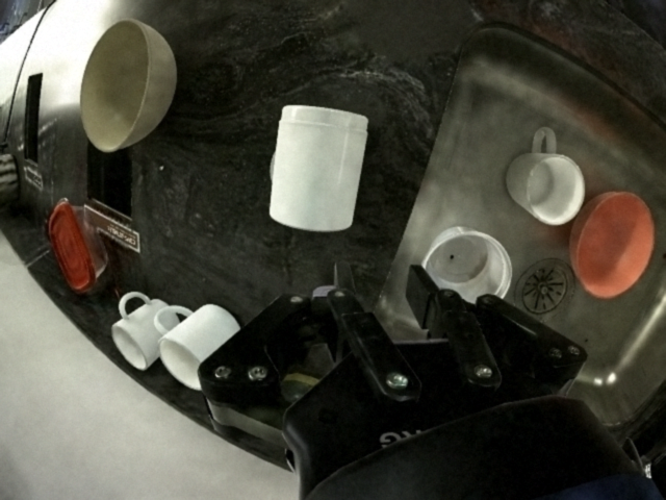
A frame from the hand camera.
<question>The white mug seen at (312, 163) and the sink basket strainer, which one is more close to the robot fingers?
a: the sink basket strainer
b: the white mug</question>
<answer>b</answer>
<question>how much to move the arm left or right and up or down so it lines up with the cream bowl seen at (111, 116)
a: left 301 mm, up 142 mm
b: right 301 mm, down 142 mm
c: right 301 mm, up 142 mm
d: left 301 mm, down 142 mm</question>
<answer>a</answer>
<question>What distance along the pointing axis separates the jaws from the red bowl seen at (609, 271)?
a: 182 mm
b: 109 mm
c: 65 mm</question>
<answer>b</answer>
<question>I need the offset from my fingertips to the point at (299, 195) along my own left/right, up/down and forward/back axes.
a: right 48 mm, up 41 mm, forward 51 mm
b: left 48 mm, down 41 mm, forward 51 mm
c: left 48 mm, up 41 mm, forward 51 mm
d: right 48 mm, down 41 mm, forward 51 mm</question>
<answer>c</answer>
<question>Does the red bowl seen at (609, 271) lie left or right of the jaws?
a: left
b: right</question>
<answer>b</answer>
<question>Before grasping the point at (433, 52), what lateral and vertical alignment move is needed?
a: right 61 mm, down 163 mm
b: left 61 mm, up 163 mm
c: right 61 mm, up 163 mm
d: left 61 mm, down 163 mm</question>
<answer>c</answer>
<question>Relative to the gripper, how far over to the left or right is the point at (401, 192)?
a: right 37 mm
b: left 37 mm</question>
<answer>a</answer>
<question>In the direction the gripper is pointing, how far off is the cream bowl seen at (111, 116)?
a: 164 mm
b: 90 mm</question>
<answer>a</answer>
